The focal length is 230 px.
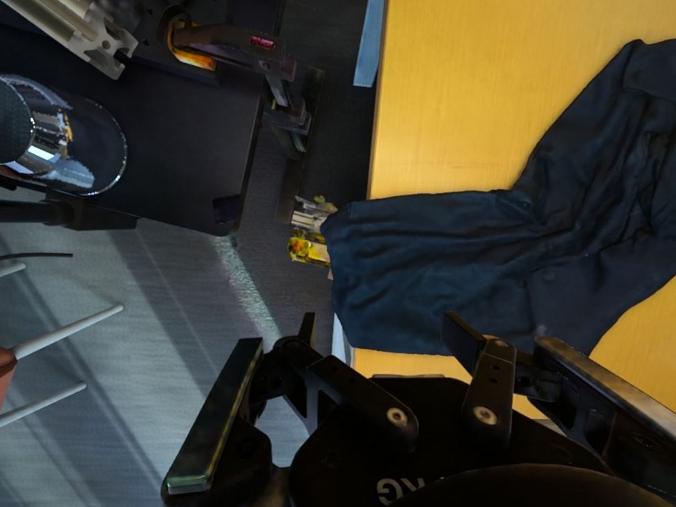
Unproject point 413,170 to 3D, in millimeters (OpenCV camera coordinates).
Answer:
(91, -100, 270)

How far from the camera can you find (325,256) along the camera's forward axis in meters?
0.68

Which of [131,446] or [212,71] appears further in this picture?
[131,446]

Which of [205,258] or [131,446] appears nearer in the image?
[205,258]

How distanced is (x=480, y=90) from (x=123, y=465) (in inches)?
76.81

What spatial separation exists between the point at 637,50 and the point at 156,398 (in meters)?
1.73

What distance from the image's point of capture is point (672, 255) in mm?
291

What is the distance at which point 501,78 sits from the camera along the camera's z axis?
26.0 centimetres

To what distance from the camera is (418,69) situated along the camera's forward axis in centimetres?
25.5

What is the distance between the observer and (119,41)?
190 millimetres

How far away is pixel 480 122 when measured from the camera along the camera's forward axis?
0.27 meters

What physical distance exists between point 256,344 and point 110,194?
252mm

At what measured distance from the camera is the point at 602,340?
12.22 inches

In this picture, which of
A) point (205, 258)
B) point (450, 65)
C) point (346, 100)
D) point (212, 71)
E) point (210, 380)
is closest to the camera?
point (212, 71)

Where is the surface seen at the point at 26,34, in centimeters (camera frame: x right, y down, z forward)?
(-28.2, -19.9, 20.7)

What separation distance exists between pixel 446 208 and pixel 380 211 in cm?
8.1

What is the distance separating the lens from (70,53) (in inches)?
8.29
